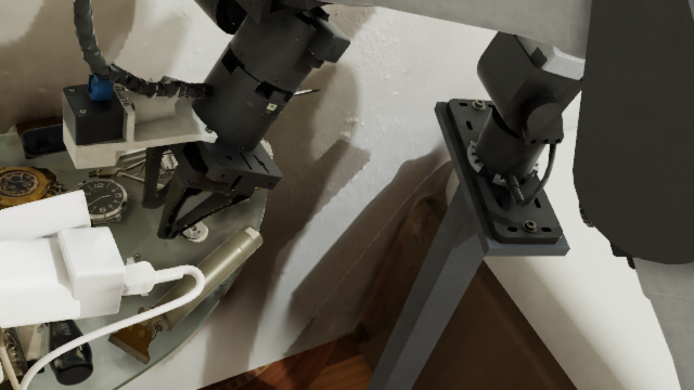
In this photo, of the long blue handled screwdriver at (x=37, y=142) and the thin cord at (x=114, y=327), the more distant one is the long blue handled screwdriver.
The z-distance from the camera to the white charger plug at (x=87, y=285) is 27.1 centimeters.
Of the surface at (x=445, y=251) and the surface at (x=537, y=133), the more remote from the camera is the surface at (x=445, y=251).
